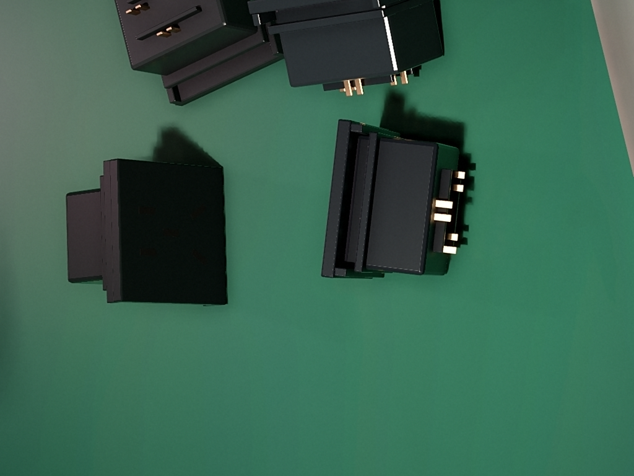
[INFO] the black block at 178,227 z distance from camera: 30 inches
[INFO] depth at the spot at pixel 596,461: 28 inches
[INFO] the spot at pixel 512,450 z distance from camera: 28 inches
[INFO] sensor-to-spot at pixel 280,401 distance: 30 inches
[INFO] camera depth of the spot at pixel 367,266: 28 inches
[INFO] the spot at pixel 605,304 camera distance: 28 inches
